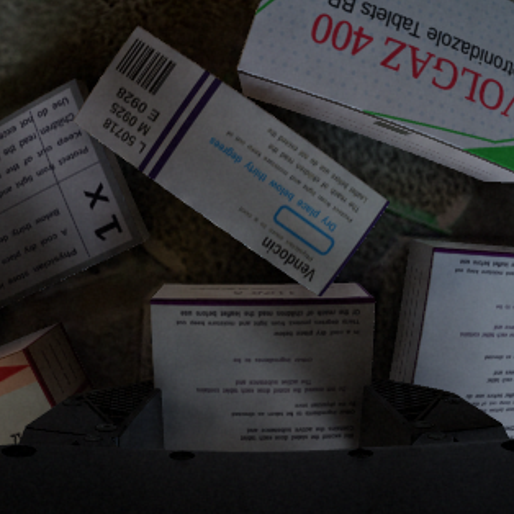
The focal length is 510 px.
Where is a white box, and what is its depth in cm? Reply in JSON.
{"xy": [239, 138], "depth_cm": 15.1}
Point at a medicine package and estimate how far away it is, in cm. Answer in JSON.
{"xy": [46, 210], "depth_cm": 18.2}
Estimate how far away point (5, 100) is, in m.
0.193
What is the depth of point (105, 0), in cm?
19.0
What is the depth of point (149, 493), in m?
0.050
